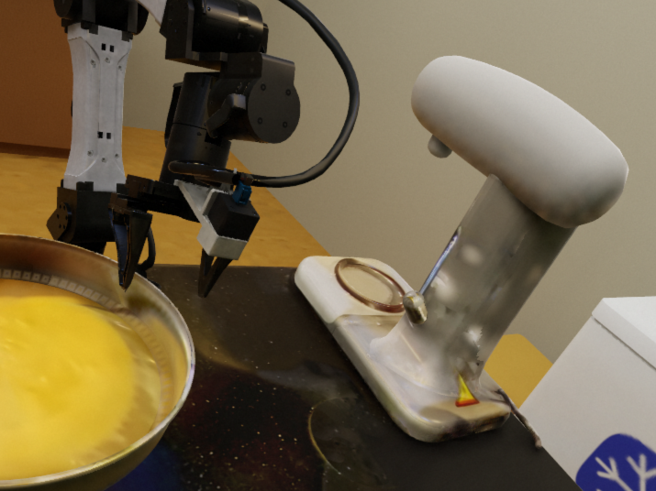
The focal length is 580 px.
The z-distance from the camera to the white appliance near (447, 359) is 34.2 inches.
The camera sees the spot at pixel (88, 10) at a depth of 26.0 inches.
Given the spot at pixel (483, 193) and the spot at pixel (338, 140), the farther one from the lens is the spot at pixel (483, 193).
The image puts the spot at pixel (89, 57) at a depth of 26.6 inches.
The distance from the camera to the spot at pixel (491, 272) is 32.2 inches.
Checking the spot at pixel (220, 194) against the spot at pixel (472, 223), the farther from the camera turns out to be the spot at pixel (472, 223).
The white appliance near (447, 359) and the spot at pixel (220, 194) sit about 20.7 inches from each other.
